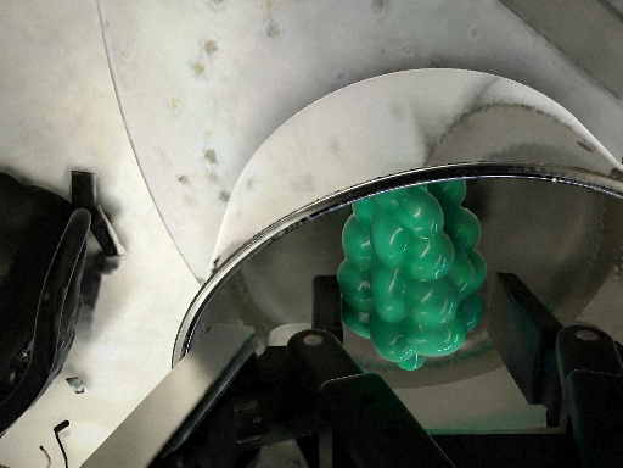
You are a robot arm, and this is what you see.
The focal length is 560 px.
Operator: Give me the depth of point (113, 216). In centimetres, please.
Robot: Approximately 88.4 cm.
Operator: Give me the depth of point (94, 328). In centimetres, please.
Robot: Approximately 104.6 cm.
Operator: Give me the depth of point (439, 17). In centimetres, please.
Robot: Approximately 14.0 cm.
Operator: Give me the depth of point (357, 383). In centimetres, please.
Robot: Approximately 10.2 cm.
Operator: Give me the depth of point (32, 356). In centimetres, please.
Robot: Approximately 71.3 cm.
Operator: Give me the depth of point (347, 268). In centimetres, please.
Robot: Approximately 15.7 cm.
